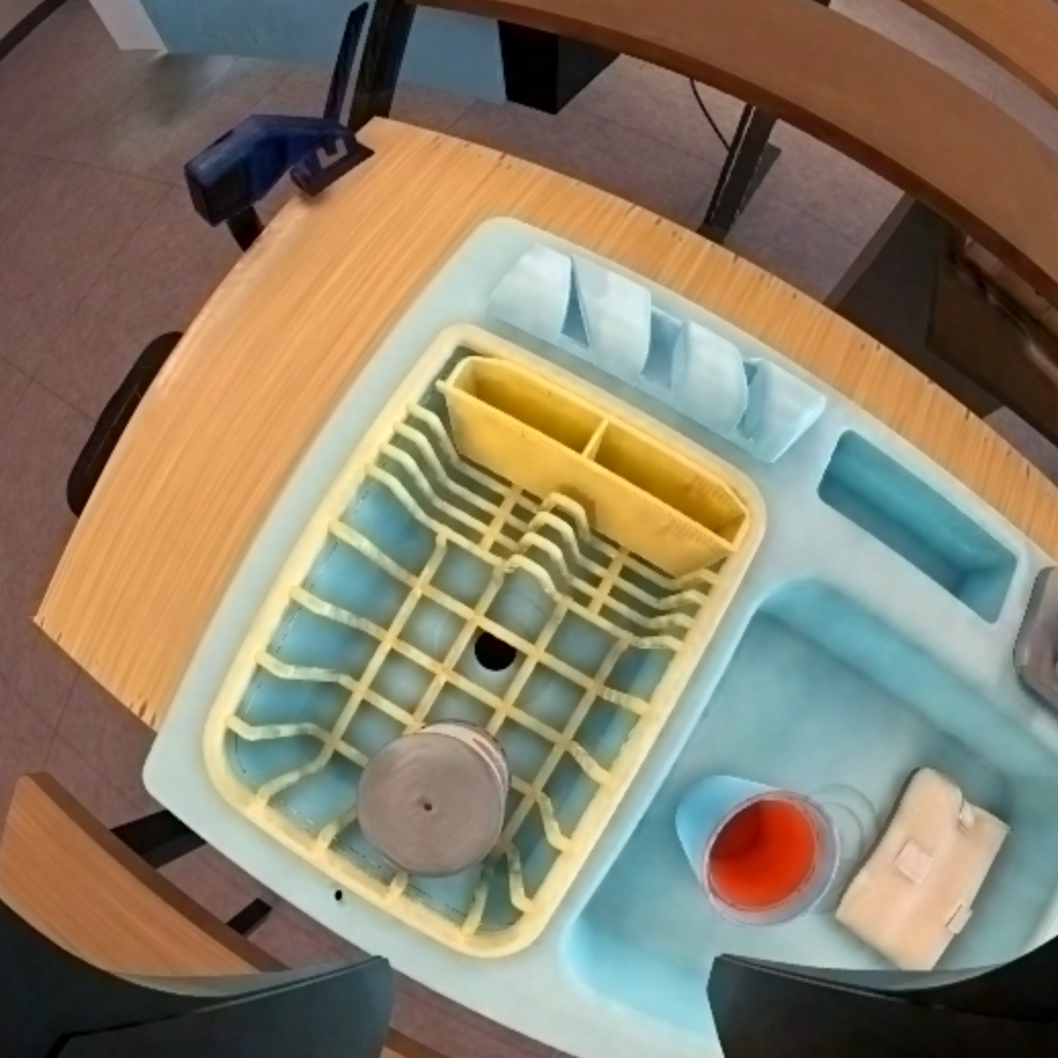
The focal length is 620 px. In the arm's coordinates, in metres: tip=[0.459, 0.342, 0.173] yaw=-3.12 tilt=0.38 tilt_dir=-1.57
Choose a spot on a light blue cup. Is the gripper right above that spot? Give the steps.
Light blue cup: pixel (727, 795)
Spot straight below the gripper: (544, 820)
Offset right in the picture: about 0.062 m
Offset up in the picture: about 0.017 m
Picture right, in the arm's axes = (cos(yaw), sin(yaw)) = (cos(-3.12), sin(-3.12)) = (-1.000, -0.022)
Picture up, in the arm's axes = (-sin(yaw), cos(yaw)) = (0.022, -1.000)
Move = offset right * picture right + offset up * picture up = 0.062 * (-1.000, -0.022) + 0.017 * (0.022, -1.000) = (-0.062, -0.018) m
Goal = tip + move = (0.459, 0.342) + (-0.062, -0.018) = (0.397, 0.324) m
Length of the move = sqrt((-0.062)^2 + (-0.018)^2) = 0.065 m
Lined up (within 0.02 m)? 0.065 >= 0.02, so no
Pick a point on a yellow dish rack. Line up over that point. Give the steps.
Yellow dish rack: pixel (657, 483)
Spot straight below the gripper: (544, 820)
Offset right in the picture: about 0.041 m
Offset up in the picture: about 0.127 m
Picture right, in the arm's axes = (cos(yaw), sin(yaw)) = (cos(-3.12), sin(-3.12)) = (-1.000, -0.022)
Picture up, in the arm's axes = (-sin(yaw), cos(yaw)) = (0.022, -1.000)
Move = offset right * picture right + offset up * picture up = 0.041 * (-1.000, -0.022) + 0.127 * (0.022, -1.000) = (-0.038, -0.128) m
Goal = tip + move = (0.459, 0.342) + (-0.038, -0.128) = (0.421, 0.214) m
Length of the move = sqrt((-0.038)^2 + (-0.128)^2) = 0.134 m
Lined up before moving (within 0.02 m)? 0.134 >= 0.02, so no
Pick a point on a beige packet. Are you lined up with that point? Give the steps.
Beige packet: pixel (934, 848)
Spot straight below the gripper: (544, 820)
Offset right in the picture: about 0.178 m
Offset up in the picture: about -0.025 m
Picture right, in the arm's axes = (cos(yaw), sin(yaw)) = (cos(-3.12), sin(-3.12)) = (-1.000, -0.022)
Picture up, in the arm's axes = (-sin(yaw), cos(yaw)) = (0.022, -1.000)
Move = offset right * picture right + offset up * picture up = 0.178 * (-1.000, -0.022) + (-0.025) * (0.022, -1.000) = (-0.179, 0.021) m
Goal = tip + move = (0.459, 0.342) + (-0.179, 0.021) = (0.280, 0.363) m
Length of the move = sqrt((-0.179)^2 + 0.021^2) = 0.180 m
Lined up (within 0.02 m)? 0.180 >= 0.02, so no
